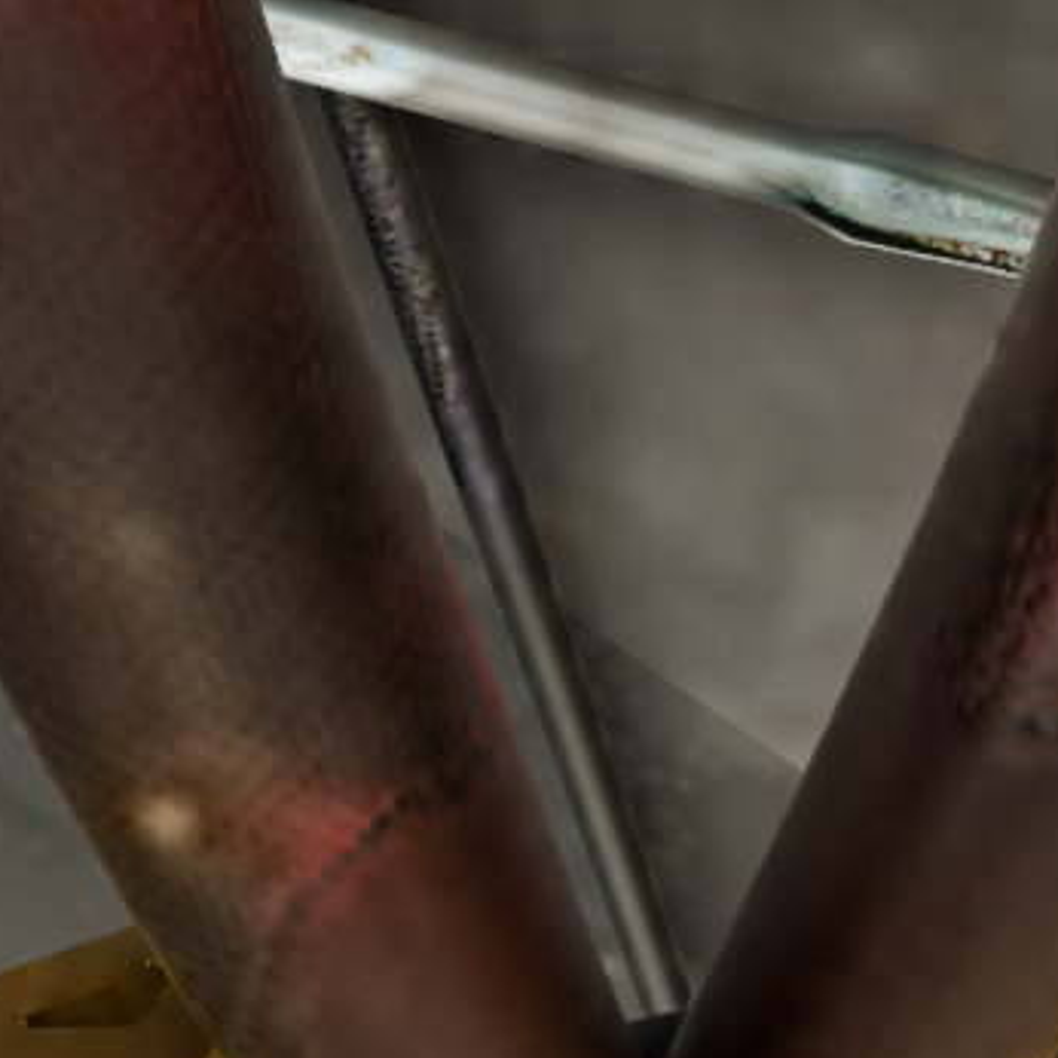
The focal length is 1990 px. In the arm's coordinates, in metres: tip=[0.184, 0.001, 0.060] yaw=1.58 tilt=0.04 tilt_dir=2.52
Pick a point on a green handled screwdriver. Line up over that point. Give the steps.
Green handled screwdriver: at (558, 707)
Going straight down, the gripper lands at: (631, 358)
Error right in the picture ≈ -0.007 m
Error up in the picture ≈ -0.028 m
Picture right, in the arm's axes = (cos(yaw), sin(yaw)) = (cos(1.58), sin(1.58)) = (-0.009, 1.000)
Picture up, in the arm's axes = (-sin(yaw), cos(yaw)) = (-1.000, -0.009)
Move = error right × picture right + error up × picture up = -0.007 × (-0.009, 1.000) + (-0.028) × (-1.000, -0.009) = (0.028, -0.007) m
Target = tip + move = (0.184, 0.001) + (0.028, -0.007) = (0.212, -0.006) m
Distance to move = √(0.028² + (-0.007)²) = 0.029 m
Lined up before moving (within 0.02 m)? 0.029 ≥ 0.02, so no
